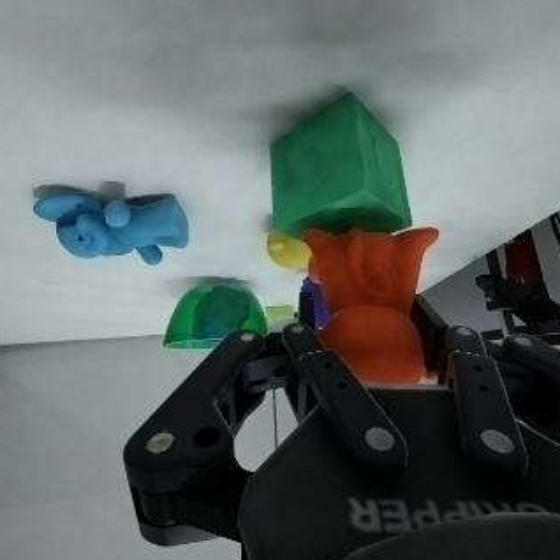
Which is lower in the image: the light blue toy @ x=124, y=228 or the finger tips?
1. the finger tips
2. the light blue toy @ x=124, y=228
1.
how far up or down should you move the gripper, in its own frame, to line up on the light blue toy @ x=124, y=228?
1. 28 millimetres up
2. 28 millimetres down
1.
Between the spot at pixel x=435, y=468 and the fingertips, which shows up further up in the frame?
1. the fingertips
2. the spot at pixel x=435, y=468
1.
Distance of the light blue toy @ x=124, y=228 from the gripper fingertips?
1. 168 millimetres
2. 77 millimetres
1.
